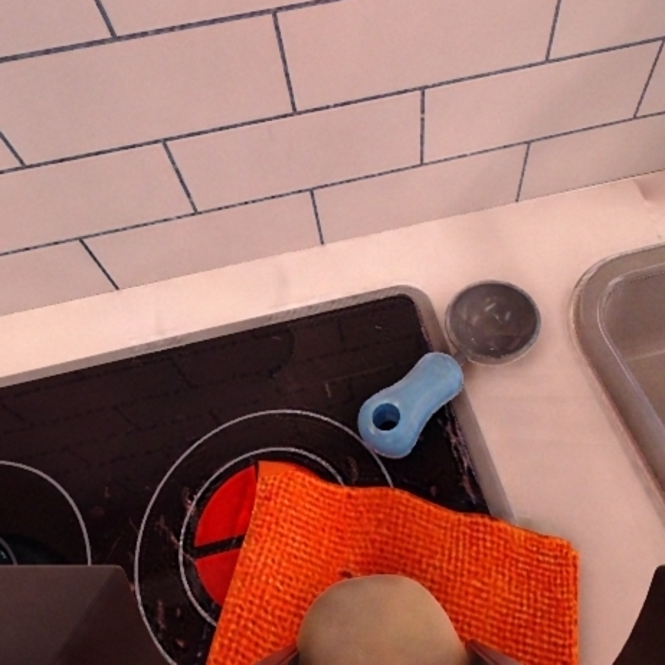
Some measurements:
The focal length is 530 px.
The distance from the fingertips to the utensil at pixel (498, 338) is 12 cm.
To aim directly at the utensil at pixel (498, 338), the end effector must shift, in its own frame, up.
